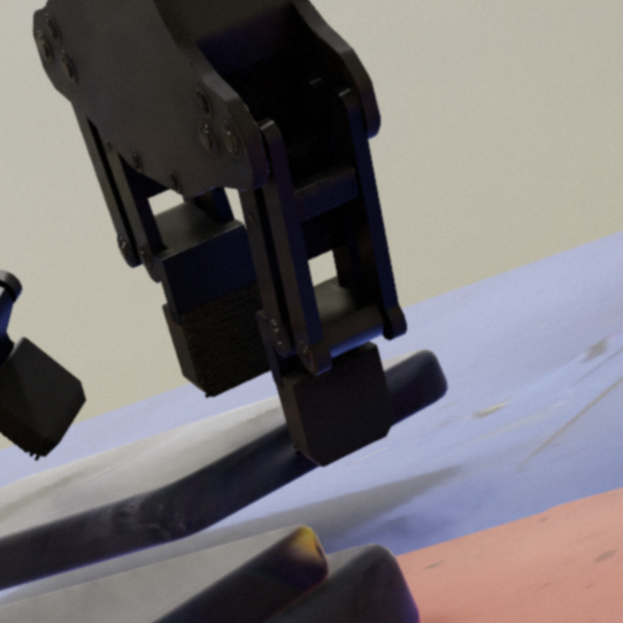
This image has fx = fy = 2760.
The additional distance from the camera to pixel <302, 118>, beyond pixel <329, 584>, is 0.109 m.
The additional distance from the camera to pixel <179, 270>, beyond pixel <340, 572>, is 0.148 m.
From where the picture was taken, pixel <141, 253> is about 0.525 m away.
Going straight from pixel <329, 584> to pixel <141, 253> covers 0.166 m.
